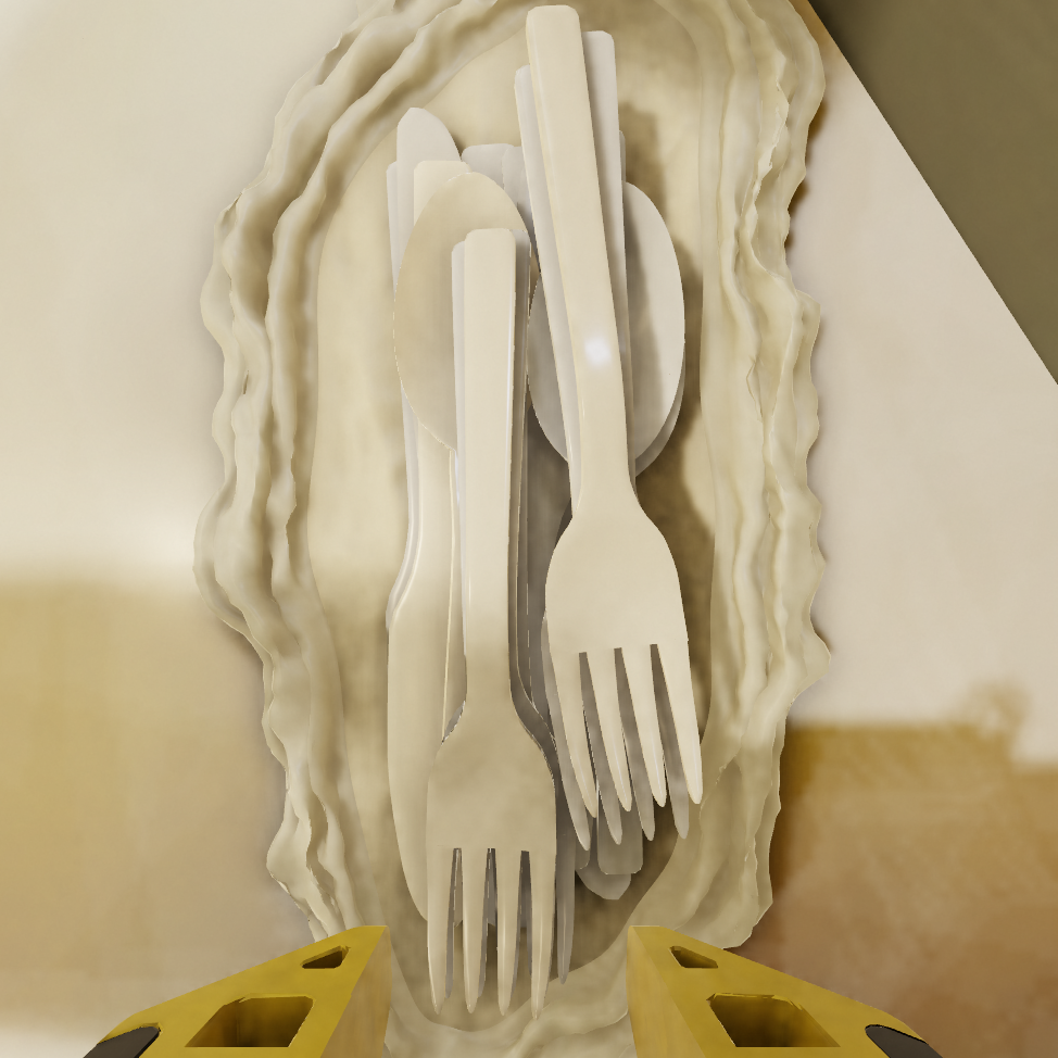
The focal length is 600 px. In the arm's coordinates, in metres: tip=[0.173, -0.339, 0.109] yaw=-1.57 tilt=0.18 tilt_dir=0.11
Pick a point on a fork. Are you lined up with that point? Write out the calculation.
Fork: pixel (635, 568)
Where the gripper would land: (509, 909)
Gap right in the image ≈ 0.023 m
Gap up in the image ≈ 0.062 m
Image right, in the arm's axes = (cos(yaw), sin(yaw)) = (cos(-1.57), sin(-1.57)) = (0.001, -1.000)
Image up, in the arm's axes = (-sin(yaw), cos(yaw)) = (1.000, 0.001)
Move = gap right * image right + gap up * image up = 0.023 * (0.001, -1.000) + 0.062 * (1.000, 0.001) = (0.062, -0.023) m
New position = tip + move = (0.173, -0.339) + (0.062, -0.023) = (0.235, -0.362) m
Length of the move = sqrt(0.062^2 + (-0.023)^2) = 0.066 m
Lined up (within 0.02 m)? 0.066 >= 0.02, so no
